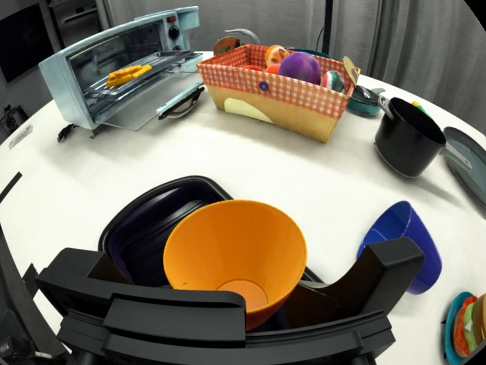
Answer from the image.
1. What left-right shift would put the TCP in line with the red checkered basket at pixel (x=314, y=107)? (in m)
Just about 0.111 m right.
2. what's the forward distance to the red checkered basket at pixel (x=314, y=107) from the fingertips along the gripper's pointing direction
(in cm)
17.9 cm.
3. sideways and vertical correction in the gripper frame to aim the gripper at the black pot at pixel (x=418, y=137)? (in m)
It's 0.247 m right and 0.110 m up.
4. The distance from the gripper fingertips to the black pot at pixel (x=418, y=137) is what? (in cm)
28.8 cm away.
